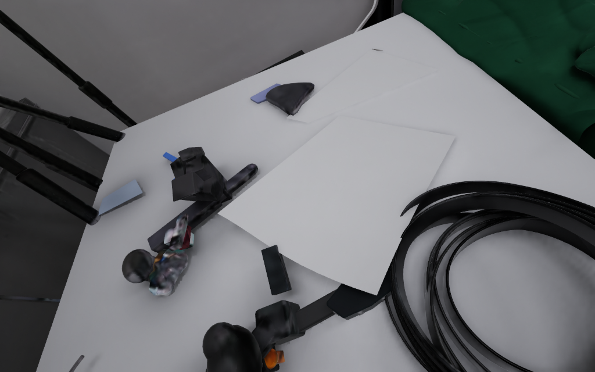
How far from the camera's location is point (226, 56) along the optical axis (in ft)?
3.755

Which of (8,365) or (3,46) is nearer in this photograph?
(8,365)

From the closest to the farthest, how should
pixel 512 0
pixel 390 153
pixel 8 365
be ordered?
1. pixel 390 153
2. pixel 512 0
3. pixel 8 365

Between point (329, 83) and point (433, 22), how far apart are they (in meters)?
0.250

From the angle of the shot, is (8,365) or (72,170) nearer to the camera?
(72,170)

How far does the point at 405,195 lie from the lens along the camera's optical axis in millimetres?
299

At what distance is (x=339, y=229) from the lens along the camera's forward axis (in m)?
0.295

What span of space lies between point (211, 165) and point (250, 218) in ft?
0.382

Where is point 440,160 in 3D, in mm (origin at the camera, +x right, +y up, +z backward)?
(193, 35, -319)

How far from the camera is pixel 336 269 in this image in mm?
260

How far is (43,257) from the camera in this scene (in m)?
0.746

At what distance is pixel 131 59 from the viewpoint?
1015 millimetres

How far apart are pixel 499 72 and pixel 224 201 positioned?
1.634 feet

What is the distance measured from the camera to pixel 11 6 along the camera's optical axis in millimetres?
793

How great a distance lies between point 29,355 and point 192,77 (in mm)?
1120

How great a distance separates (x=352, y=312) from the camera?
0.244 meters

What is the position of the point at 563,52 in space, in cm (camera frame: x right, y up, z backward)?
(36.7, 18.4, -32.7)
